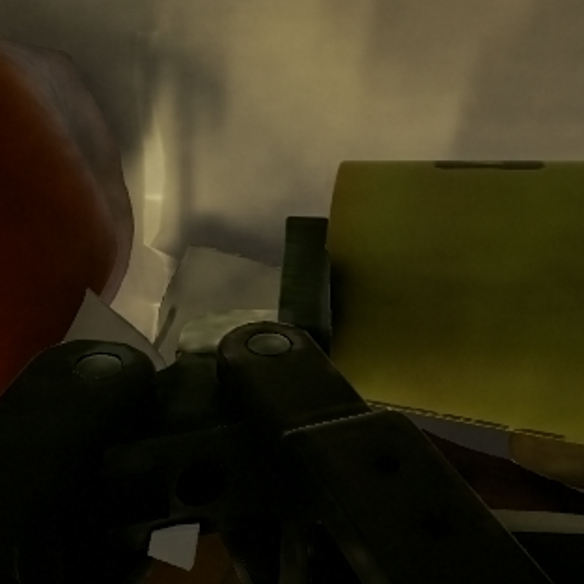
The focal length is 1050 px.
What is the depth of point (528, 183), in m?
0.154
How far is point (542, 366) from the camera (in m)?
0.146
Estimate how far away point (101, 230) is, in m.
0.168
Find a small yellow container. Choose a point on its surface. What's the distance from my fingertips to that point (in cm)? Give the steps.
Where the fingertips would meet: pixel (495, 272), depth ≈ 17.2 cm
Small yellow container: pixel (543, 316), depth ≈ 14.5 cm
Forward = object depth - fingertip depth = 14.5 - 17.2 = -2.7 cm
Right of the fingertips ≈ 0.3 cm
Down from the fingertips ≈ 0.4 cm
Total distance = sqrt(forward^2 + right^2 + down^2) = sqrt((-2.7)^2 + 0.3^2 + 0.4^2) = 2.7 cm
